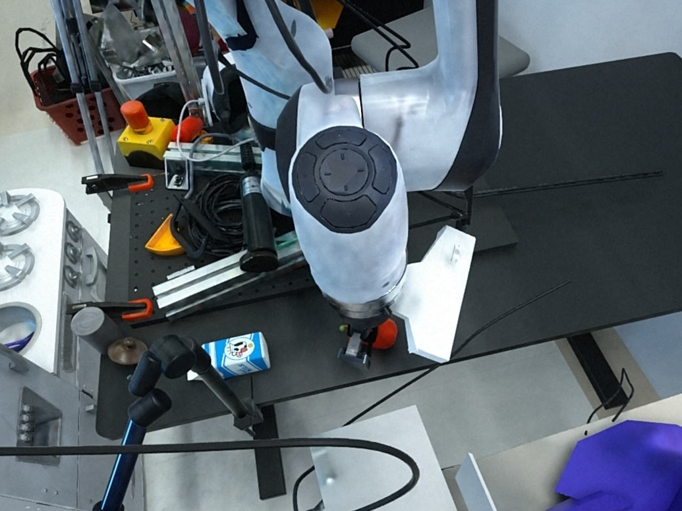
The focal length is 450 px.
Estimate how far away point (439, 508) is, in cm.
39.1
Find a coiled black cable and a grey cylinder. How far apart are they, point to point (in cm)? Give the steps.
Coiled black cable: pixel (236, 242), depth ≈ 68.1 cm
Grey cylinder: pixel (85, 321), depth ≈ 59.1 cm
Gap across the image ≈ 21.1 cm
Depth gap = 68.1 - 59.1 = 9.0 cm
Distance = sqrt(gap across the image^2 + depth gap^2) = sqrt(21.1^2 + 9.0^2) = 22.9 cm
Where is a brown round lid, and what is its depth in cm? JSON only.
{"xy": [122, 348], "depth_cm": 60.6}
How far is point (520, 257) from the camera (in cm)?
71.1
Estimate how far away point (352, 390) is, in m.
1.347
